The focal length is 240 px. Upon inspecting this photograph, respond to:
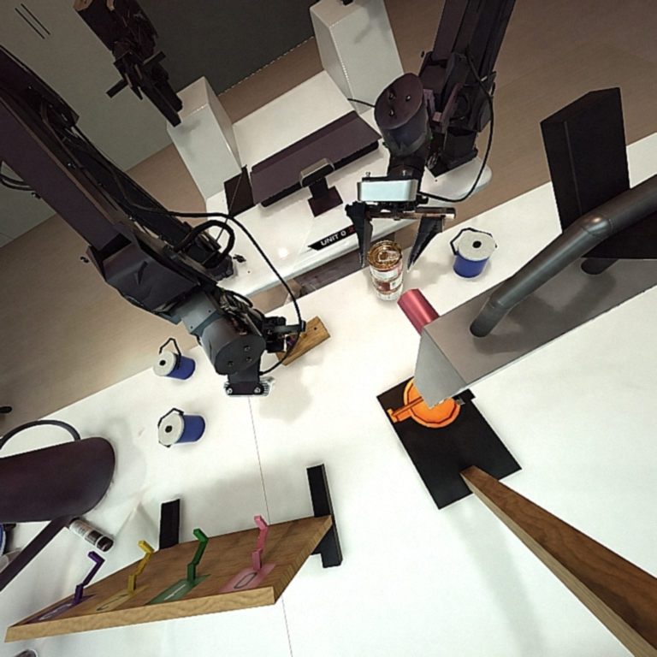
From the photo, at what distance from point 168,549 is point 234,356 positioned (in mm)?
401

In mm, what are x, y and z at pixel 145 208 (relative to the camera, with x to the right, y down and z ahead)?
(-166, -108, 215)

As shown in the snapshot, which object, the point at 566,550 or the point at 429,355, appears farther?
the point at 566,550

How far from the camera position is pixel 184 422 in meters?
0.444

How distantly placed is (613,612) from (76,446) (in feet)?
2.472

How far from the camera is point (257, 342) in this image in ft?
0.860

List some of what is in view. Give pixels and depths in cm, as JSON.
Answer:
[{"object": "rack", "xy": [170, 577], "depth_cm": 27.3}, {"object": "dark rectangular panel", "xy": [266, 180], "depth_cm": 66.8}, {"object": "grey rectangular block", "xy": [493, 346], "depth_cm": 5.8}]

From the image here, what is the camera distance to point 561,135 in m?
0.033

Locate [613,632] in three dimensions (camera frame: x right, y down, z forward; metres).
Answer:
(0.119, 0.127, 0.100)

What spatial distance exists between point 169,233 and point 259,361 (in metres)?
0.301

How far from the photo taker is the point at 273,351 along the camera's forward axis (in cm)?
37.9

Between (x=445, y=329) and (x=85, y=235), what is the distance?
28.7 centimetres

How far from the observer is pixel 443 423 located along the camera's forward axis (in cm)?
29.7

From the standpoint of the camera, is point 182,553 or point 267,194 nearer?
point 182,553

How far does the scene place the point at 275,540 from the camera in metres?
0.307

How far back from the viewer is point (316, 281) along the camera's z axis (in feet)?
2.815

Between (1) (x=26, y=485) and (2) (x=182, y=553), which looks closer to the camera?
(2) (x=182, y=553)

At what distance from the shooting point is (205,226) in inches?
9.57
